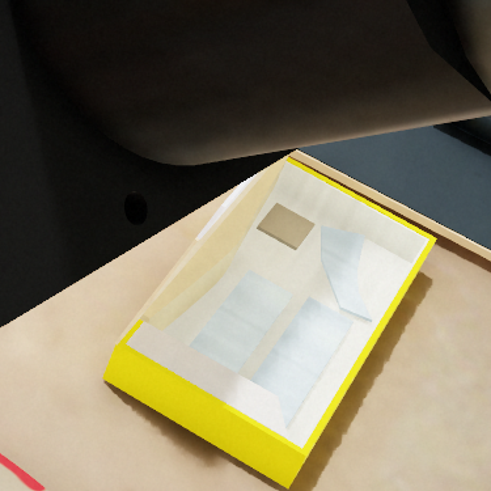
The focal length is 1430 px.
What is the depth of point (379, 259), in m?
0.447
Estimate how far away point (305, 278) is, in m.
0.429
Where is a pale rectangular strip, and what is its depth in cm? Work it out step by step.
Location: (257, 313)
Edge pixels: (219, 305), (263, 336)
Apparent size = sqrt((263 - 219)^2 + (336 - 305)^2) = 54 px
Actual size: about 1.5 cm
Depth = focal length * actual size / apparent size = 1430 * 1.5 / 54 = 39.7 cm
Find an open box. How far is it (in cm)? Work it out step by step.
Location: (193, 393)
Edge pixels: (182, 256), (362, 364)
Apparent size = sqrt((362 - 182)^2 + (364 - 256)^2) = 210 px
Actual size: about 5.8 cm
Depth = focal length * actual size / apparent size = 1430 * 5.8 / 210 = 39.5 cm
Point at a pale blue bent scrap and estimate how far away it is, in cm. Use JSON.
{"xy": [347, 244], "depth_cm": 44.5}
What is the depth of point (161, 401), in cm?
36.9
